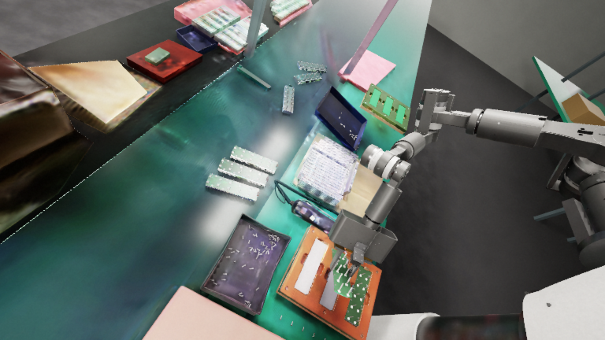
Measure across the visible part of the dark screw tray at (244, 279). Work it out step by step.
True size ≈ 15.6 cm
Opposite edges: (221, 251), (272, 276)
Size in the image = √((272 − 221)² + (276 − 251)²) = 57 px
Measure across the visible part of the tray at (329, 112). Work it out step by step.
True size ≈ 27.5 cm
Opposite edges: (321, 99), (361, 138)
Size in the image = √((361 − 321)² + (138 − 99)²) = 56 px
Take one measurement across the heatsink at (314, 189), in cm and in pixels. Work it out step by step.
True size ≈ 16.2 cm
Opposite edges: (299, 180), (338, 203)
Size in the image = √((338 − 299)² + (203 − 180)²) = 45 px
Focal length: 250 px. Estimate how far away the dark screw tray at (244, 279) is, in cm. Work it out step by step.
Depth = focal length × true size / size in the image = 250 × 15.6 / 57 = 68.4 cm
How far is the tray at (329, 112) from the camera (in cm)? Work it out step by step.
Depth = focal length × true size / size in the image = 250 × 27.5 / 56 = 122.8 cm
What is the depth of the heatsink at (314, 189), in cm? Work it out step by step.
Depth = focal length × true size / size in the image = 250 × 16.2 / 45 = 90.0 cm
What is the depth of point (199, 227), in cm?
70.8
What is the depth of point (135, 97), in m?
0.611
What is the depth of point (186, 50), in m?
1.000
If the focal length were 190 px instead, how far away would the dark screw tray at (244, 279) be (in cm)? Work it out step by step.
Depth = focal length × true size / size in the image = 190 × 15.6 / 57 = 52.0 cm
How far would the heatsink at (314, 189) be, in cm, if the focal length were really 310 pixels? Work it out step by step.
Depth = focal length × true size / size in the image = 310 × 16.2 / 45 = 111.6 cm
